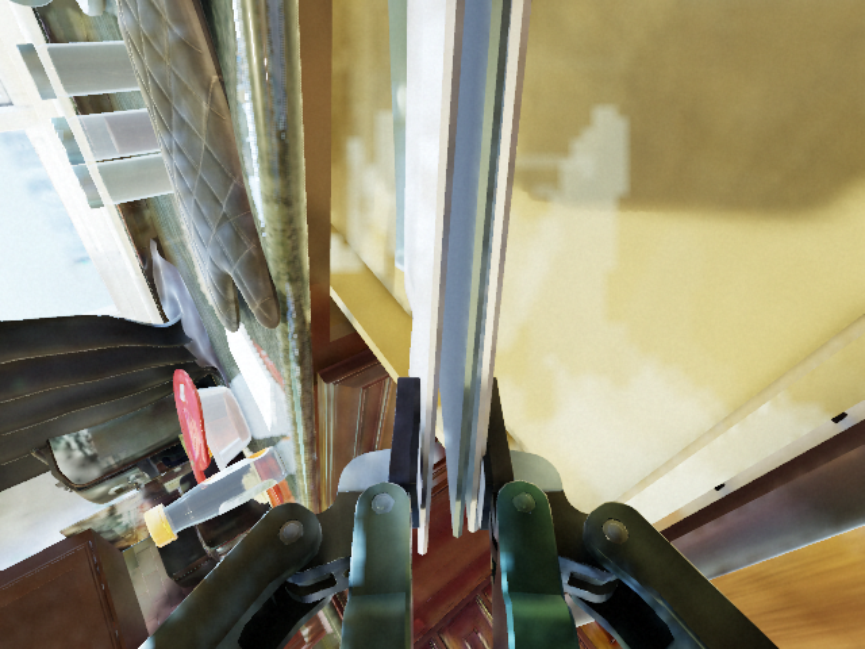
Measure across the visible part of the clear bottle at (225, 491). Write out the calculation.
Actual span ≈ 5.5 cm
Edge pixels: (216, 473), (233, 507)
Apparent span = sqrt((233 - 216)^2 + (507 - 473)^2) = 38 px
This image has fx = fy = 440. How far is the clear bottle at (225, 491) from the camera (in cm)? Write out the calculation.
Depth = focal length * actual span / apparent span = 440 * 5.5 / 38 = 63.7 cm
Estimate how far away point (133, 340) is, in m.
0.901
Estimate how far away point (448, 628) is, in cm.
121.1
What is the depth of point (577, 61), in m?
0.248
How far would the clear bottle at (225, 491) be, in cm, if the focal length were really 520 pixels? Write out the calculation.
Depth = focal length * actual span / apparent span = 520 * 5.5 / 38 = 75.3 cm
